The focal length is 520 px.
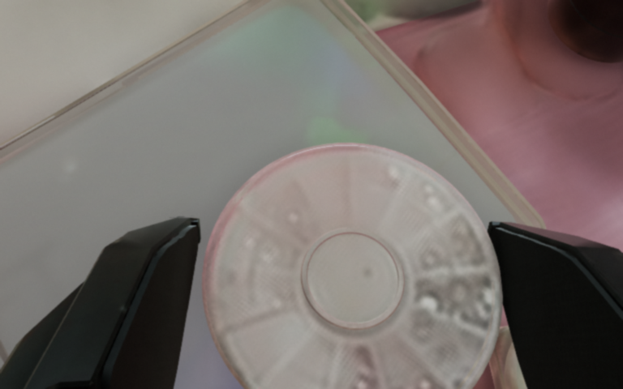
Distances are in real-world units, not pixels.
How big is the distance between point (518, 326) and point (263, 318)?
4.7 centimetres

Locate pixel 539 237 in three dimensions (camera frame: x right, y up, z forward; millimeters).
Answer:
(39, -7, 90)

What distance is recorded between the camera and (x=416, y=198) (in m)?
0.107

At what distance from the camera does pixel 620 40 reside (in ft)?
0.542

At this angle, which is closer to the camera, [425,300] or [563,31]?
[425,300]

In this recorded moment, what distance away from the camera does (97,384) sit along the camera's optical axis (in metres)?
0.056

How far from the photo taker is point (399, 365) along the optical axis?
95mm

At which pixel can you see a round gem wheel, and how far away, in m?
[331, 262], 0.102 m

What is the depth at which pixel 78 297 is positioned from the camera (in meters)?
0.066

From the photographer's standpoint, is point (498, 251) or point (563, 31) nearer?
point (498, 251)

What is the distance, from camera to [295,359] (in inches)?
3.75

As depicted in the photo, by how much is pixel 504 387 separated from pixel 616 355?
75 mm

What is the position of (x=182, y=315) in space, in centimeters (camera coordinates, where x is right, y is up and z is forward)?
(-2.3, -2.2, 9.3)

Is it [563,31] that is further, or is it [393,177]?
[563,31]

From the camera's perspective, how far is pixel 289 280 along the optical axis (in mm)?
100

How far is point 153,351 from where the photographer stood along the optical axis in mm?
75

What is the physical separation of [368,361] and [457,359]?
1.7 cm
